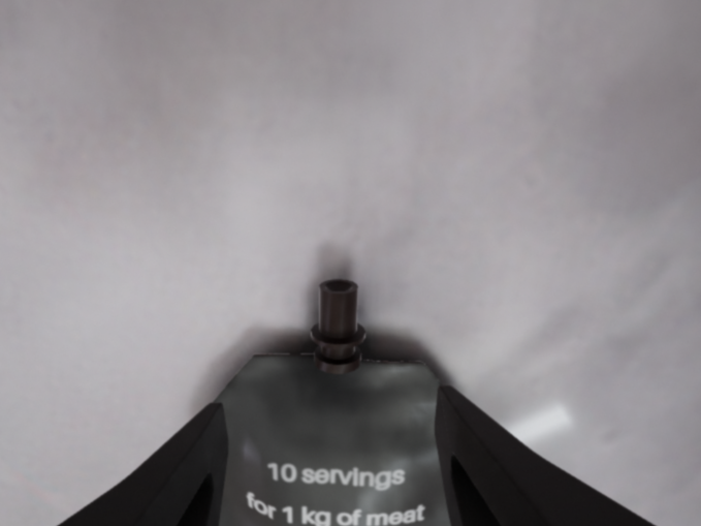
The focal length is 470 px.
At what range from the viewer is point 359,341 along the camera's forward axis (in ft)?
0.438

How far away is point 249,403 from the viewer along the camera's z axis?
14.5 centimetres

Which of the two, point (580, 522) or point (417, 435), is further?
point (417, 435)

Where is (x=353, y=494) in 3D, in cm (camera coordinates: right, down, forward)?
(0.1, 7.2, 14.8)

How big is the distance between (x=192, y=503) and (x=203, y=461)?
0.038 ft

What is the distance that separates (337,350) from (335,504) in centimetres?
5.4

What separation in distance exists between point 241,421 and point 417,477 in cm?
5.8

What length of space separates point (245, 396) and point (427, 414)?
56 mm

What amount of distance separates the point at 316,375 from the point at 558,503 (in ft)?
0.292

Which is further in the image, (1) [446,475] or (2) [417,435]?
(2) [417,435]

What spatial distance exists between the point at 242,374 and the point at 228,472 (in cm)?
3.8

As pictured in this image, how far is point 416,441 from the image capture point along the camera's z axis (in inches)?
5.76

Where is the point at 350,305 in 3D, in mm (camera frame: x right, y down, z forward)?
(0, 12, 130)

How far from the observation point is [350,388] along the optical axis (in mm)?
142

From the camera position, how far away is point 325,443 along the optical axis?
14.5 centimetres

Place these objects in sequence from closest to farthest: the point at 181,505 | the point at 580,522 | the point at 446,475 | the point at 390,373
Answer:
the point at 580,522 < the point at 181,505 < the point at 446,475 < the point at 390,373

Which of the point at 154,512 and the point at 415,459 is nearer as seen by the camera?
the point at 154,512

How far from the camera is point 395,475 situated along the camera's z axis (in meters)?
0.148

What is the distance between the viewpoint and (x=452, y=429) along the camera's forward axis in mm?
95

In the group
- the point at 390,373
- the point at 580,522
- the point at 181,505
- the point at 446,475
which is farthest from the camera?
the point at 390,373

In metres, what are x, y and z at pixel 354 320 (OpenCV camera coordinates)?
(0.001, 0.017, 0.134)

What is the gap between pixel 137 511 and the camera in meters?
0.066

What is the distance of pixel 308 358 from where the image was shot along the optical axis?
14.2cm
